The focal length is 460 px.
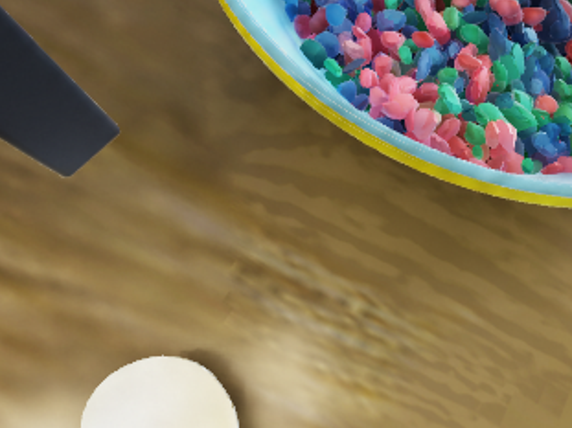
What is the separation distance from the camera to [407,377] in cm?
13.5

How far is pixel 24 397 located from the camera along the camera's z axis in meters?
0.148

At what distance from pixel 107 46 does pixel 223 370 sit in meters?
0.119

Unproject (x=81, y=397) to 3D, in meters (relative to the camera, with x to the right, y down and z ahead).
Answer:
(-0.053, 0.051, 0.146)

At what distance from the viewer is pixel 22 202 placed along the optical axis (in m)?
0.166

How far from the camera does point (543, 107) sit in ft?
0.366

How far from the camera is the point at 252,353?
0.143 meters

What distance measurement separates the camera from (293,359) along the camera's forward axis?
0.141m

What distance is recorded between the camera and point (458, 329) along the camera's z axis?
13.7 cm

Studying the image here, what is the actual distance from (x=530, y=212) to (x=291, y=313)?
88 mm

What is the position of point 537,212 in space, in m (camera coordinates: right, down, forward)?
(0.089, -0.001, 0.144)

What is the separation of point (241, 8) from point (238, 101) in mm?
76

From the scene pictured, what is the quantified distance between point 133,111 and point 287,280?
0.079 m

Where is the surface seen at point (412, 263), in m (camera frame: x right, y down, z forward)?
(0.043, 0.016, 0.145)

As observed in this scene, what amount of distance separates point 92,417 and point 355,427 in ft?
0.226

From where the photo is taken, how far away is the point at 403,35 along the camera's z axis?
123mm

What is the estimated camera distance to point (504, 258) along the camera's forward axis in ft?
0.462

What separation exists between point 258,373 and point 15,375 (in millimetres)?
65
